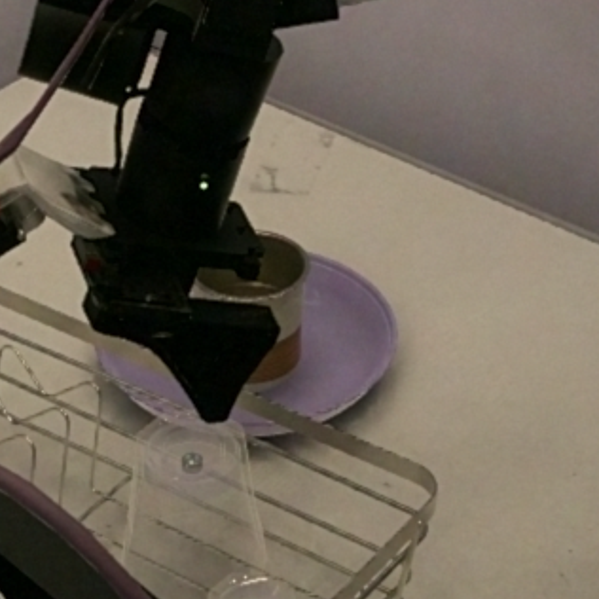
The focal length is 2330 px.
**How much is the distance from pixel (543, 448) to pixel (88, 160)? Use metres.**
0.45 m

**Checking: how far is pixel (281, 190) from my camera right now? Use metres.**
1.69 m

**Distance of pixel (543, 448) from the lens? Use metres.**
1.45 m

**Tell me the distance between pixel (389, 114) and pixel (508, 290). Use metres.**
0.23 m

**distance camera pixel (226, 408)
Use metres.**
1.23 m

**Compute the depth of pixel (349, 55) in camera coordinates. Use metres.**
1.77 m

